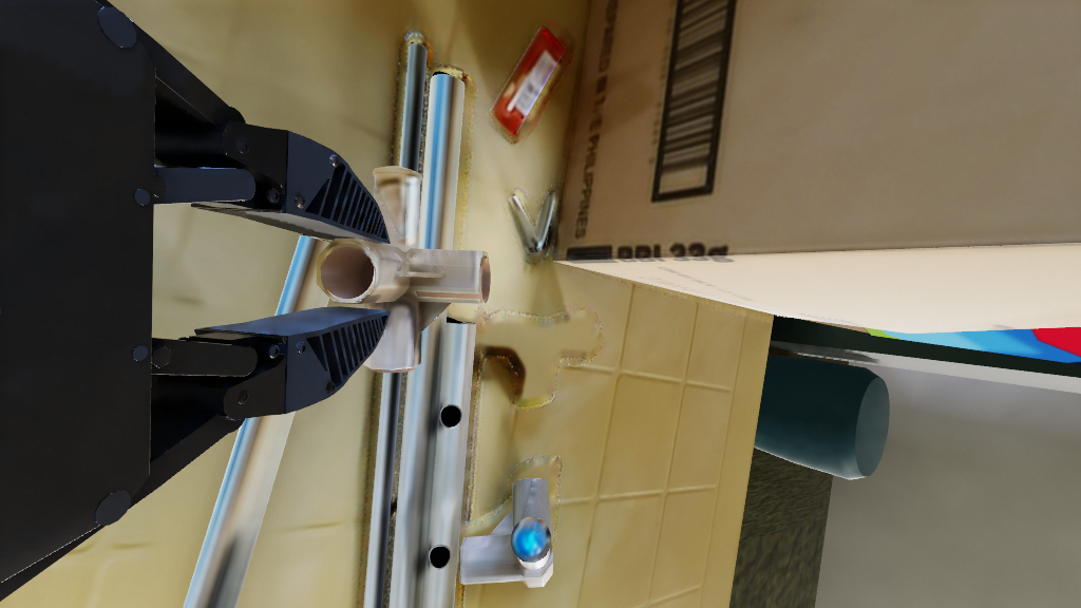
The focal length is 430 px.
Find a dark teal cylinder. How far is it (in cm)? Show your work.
Position in the image: (821, 395)
Edge pixels: (815, 469), (833, 362)
Size in the image = √((833 - 815)² + (469 - 362)²) = 109 px
True size ≈ 44.8 cm
Distance = focal length · true size / size in the image = 430 · 44.8 / 109 = 176.7 cm
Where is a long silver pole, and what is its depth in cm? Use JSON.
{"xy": [245, 491], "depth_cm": 19.5}
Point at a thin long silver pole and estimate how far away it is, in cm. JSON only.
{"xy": [377, 542], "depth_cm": 24.5}
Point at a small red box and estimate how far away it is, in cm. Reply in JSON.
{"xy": [542, 67], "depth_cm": 29.4}
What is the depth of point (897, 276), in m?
0.19
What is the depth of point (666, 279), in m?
0.31
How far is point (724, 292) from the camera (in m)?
0.33
